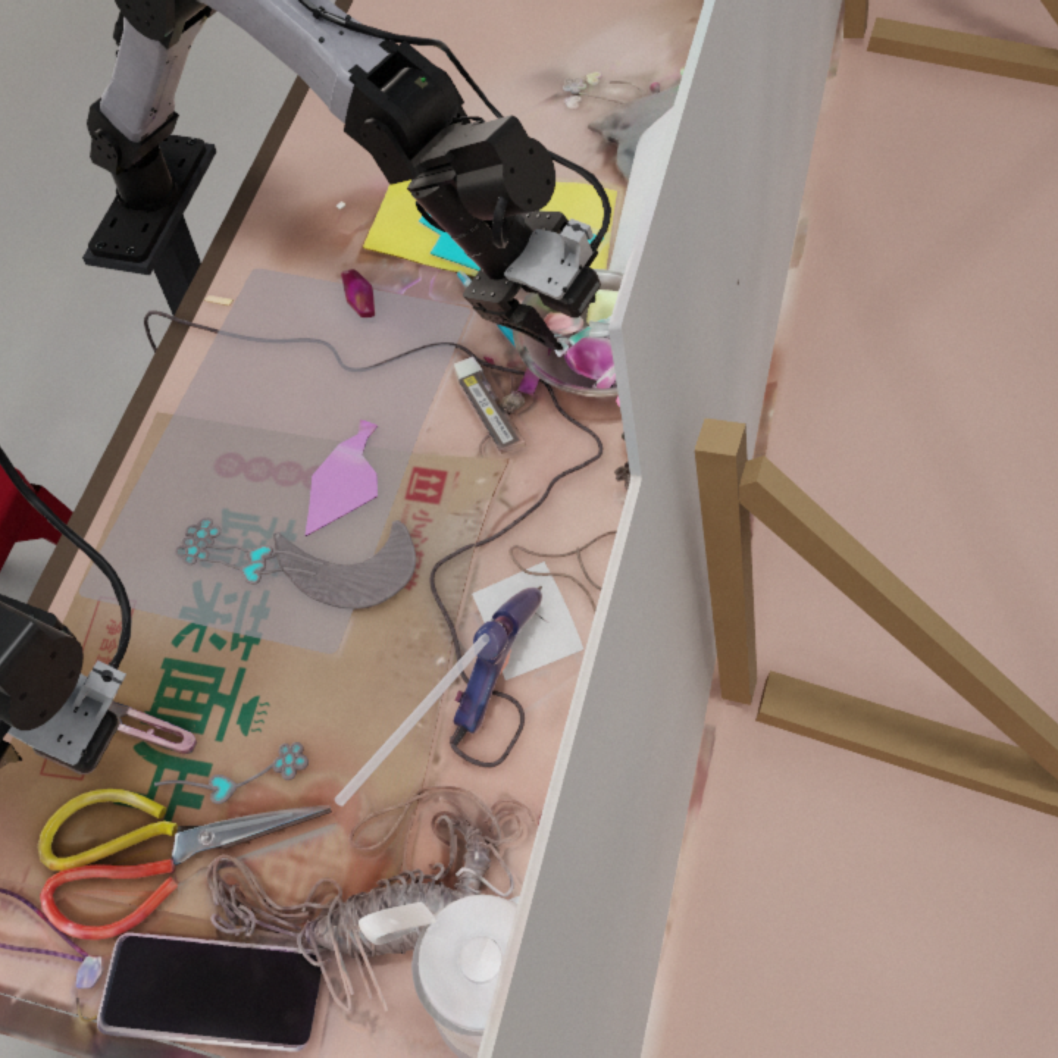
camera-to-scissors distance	35 inches
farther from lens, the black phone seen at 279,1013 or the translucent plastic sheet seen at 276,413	The translucent plastic sheet
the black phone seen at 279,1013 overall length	6 inches
